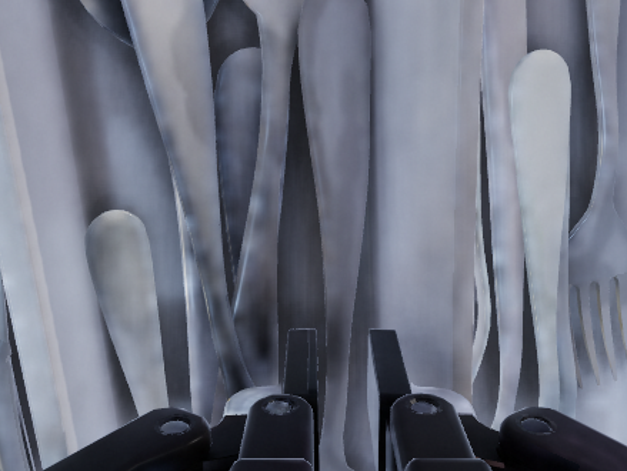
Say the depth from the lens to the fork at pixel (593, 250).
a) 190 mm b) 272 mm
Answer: a
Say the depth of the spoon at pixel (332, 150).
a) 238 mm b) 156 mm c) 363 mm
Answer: b
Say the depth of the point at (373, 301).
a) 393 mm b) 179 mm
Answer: b
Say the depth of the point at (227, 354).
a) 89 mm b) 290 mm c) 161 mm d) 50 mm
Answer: c
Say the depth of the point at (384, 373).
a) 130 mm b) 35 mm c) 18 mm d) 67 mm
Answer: a
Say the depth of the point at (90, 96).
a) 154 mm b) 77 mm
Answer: a
